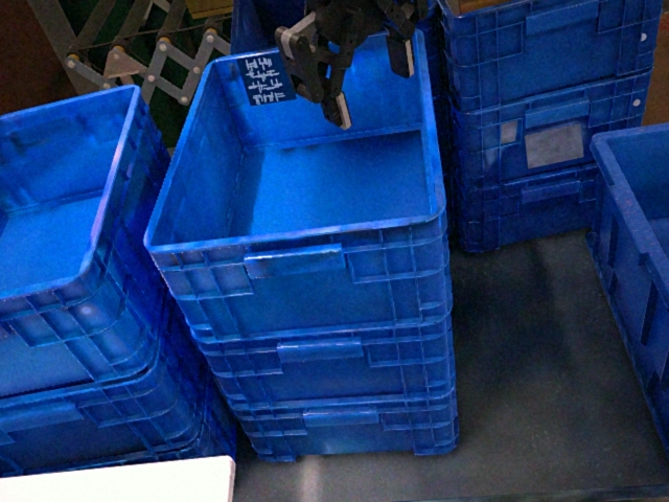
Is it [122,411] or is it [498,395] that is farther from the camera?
[498,395]

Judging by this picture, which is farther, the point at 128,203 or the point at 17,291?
the point at 128,203

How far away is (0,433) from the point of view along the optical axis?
78.3 cm

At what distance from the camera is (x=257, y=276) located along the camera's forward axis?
656 millimetres

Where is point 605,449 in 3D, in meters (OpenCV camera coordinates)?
(0.398, 0.290, 0.907)

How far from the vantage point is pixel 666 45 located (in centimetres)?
126.4

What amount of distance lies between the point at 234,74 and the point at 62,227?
36.2 cm

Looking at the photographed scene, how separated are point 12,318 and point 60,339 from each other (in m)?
0.053

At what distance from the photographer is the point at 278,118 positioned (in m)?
0.991

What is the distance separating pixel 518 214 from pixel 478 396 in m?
0.352

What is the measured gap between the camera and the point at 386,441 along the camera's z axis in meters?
0.929

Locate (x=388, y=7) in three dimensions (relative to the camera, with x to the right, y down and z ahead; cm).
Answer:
(4.1, -18.7, 47.7)

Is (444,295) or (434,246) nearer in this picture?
(434,246)

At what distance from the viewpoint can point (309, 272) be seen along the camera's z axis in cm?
65.0

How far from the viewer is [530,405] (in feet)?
3.204

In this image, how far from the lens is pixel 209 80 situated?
0.898m

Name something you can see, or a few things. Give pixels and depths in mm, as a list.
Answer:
- crate (332, 423): 873 mm

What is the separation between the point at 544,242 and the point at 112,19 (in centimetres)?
158.0
